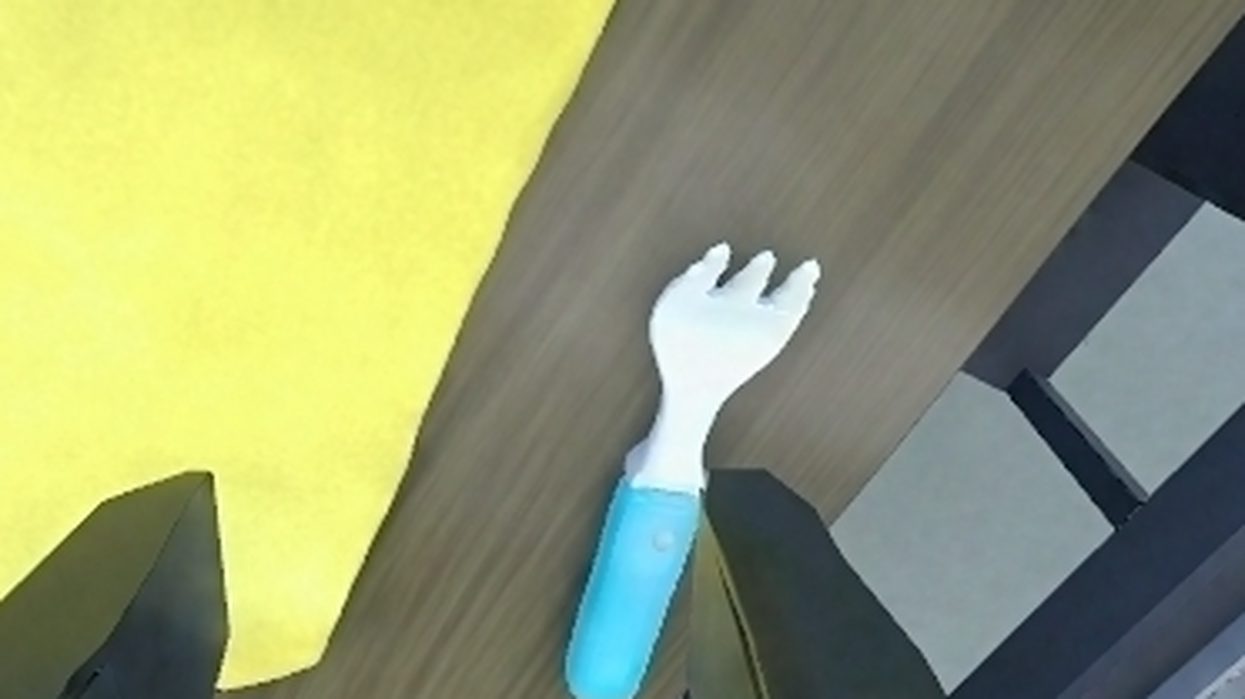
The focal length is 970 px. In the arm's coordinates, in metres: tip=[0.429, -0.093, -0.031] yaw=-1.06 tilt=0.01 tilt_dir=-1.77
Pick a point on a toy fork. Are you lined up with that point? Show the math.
Toy fork: pixel (624, 603)
Going straight down, the gripper lands at: (468, 316)
Offset right in the picture ≈ 0.026 m
Offset up in the picture ≈ -0.052 m
Picture right, in the arm's axes = (cos(yaw), sin(yaw)) = (cos(-1.06), sin(-1.06)) = (0.489, -0.872)
Picture up, in the arm's axes = (-sin(yaw), cos(yaw)) = (0.872, 0.489)
Move = offset right · picture right + offset up · picture up = 0.026 · (0.489, -0.872) + (-0.052) · (0.872, 0.489) = (-0.033, -0.048) m
New position = tip + move = (0.429, -0.093) + (-0.033, -0.048) = (0.396, -0.141) m
Length of the move = √((-0.033)² + (-0.048)²) = 0.058 m
Lined up (within 0.02 m)? 0.058 ≥ 0.02, so no
